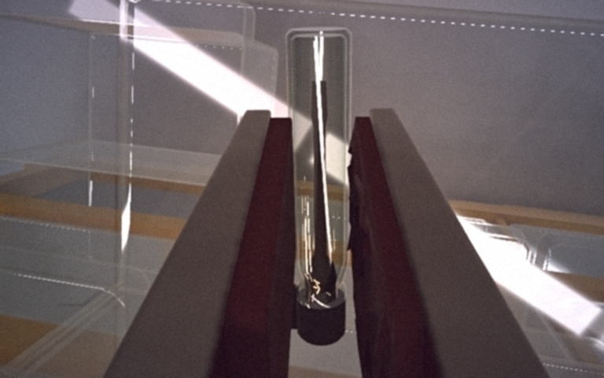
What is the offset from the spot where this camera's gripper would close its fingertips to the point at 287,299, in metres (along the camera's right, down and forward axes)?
(-0.004, 0.013, -0.020)

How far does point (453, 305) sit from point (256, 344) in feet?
0.04

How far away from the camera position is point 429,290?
0.04m

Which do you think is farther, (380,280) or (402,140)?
(402,140)

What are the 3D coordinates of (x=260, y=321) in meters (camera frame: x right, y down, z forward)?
(-0.003, 0.009, 0.037)

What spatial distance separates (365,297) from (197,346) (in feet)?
0.09

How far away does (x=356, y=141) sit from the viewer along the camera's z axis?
0.220ft

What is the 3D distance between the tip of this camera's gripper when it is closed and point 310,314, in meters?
0.02

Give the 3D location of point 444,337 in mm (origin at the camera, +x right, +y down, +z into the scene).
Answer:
(9, 9, 34)

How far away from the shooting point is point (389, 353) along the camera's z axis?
0.128ft

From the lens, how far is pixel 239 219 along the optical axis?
48mm

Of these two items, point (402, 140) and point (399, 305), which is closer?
point (399, 305)

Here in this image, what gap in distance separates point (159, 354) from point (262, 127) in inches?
1.57

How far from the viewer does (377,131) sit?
2.62 inches

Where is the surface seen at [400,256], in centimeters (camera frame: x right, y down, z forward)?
(0.8, 0.5, 4.3)

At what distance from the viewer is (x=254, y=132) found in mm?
67

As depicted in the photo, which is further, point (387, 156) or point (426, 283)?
point (387, 156)

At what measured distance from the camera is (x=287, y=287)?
0.06 metres

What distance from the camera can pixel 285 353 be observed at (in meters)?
0.06

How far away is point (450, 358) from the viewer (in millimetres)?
32
